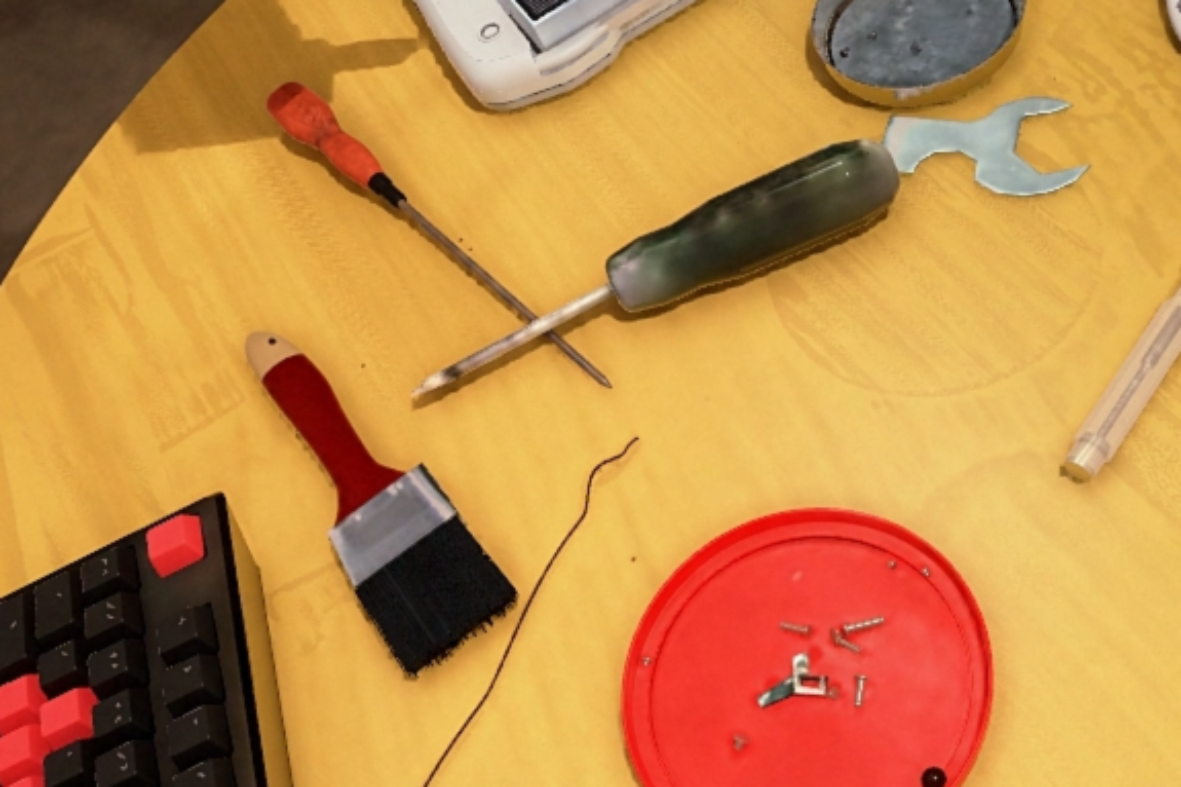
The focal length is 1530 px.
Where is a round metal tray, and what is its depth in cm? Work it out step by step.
Pixel: (966, 54)
Edge pixels: (811, 20), (1022, 20)
Size in the image = 1022 - 811 = 211 px
Actual size ≈ 8.8 cm
Depth = focal length * actual size / size in the image = 1530 * 8.8 / 211 = 63.8 cm
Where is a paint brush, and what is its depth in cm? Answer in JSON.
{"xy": [395, 516], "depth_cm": 55.6}
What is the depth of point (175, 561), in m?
0.531
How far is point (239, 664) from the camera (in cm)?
50.4
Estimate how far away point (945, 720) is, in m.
0.474
